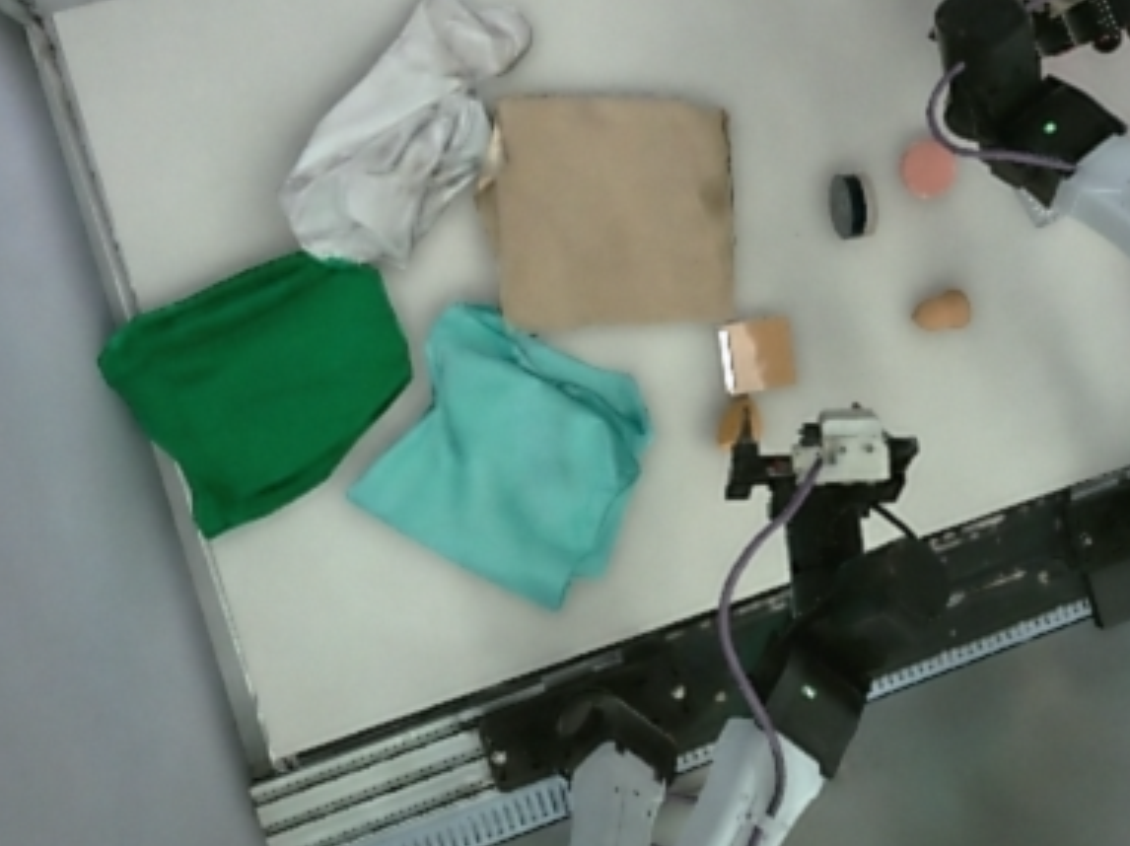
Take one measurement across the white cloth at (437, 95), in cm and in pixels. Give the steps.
Real size ≈ 29.3 cm
Edge pixels: (315, 257), (506, 6)
Size in the image = √((506 - 315)² + (257 - 6)²) = 315 px
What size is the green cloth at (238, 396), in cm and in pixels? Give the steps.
Real size ≈ 23.7 cm
Edge pixels: (152, 440), (396, 318)
Size in the image = √((396 - 152)² + (440 - 318)²) = 273 px
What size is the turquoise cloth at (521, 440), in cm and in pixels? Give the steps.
Real size ≈ 21.8 cm
Edge pixels: (460, 564), (566, 352)
Size in the image = √((566 - 460)² + (564 - 352)²) = 237 px
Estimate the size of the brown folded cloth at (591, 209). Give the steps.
Real size ≈ 24.0 cm
Edge pixels: (479, 215), (733, 203)
Size in the image = √((733 - 479)² + (215 - 203)²) = 254 px
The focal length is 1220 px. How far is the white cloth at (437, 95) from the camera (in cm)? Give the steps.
Depth = focal length · real size / size in the image = 1220 · 29.3 / 315 = 113.5 cm
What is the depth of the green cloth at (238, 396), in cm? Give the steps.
Depth = focal length · real size / size in the image = 1220 · 23.7 / 273 = 105.9 cm
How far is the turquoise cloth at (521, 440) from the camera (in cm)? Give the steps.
Depth = focal length · real size / size in the image = 1220 · 21.8 / 237 = 112.2 cm
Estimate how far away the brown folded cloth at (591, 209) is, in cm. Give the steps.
Depth = focal length · real size / size in the image = 1220 · 24.0 / 254 = 115.3 cm
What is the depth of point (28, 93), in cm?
106.1
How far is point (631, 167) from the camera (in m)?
1.135
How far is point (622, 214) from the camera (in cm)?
113.7
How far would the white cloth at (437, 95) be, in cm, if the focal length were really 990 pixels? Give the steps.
Depth = focal length · real size / size in the image = 990 · 29.3 / 315 = 92.1 cm
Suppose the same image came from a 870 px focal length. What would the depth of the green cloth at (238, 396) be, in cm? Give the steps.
Depth = focal length · real size / size in the image = 870 · 23.7 / 273 = 75.5 cm
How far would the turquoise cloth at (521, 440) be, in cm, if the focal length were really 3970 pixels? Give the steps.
Depth = focal length · real size / size in the image = 3970 · 21.8 / 237 = 365.2 cm
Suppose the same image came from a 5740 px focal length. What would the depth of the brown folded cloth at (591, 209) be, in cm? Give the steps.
Depth = focal length · real size / size in the image = 5740 · 24.0 / 254 = 542.4 cm
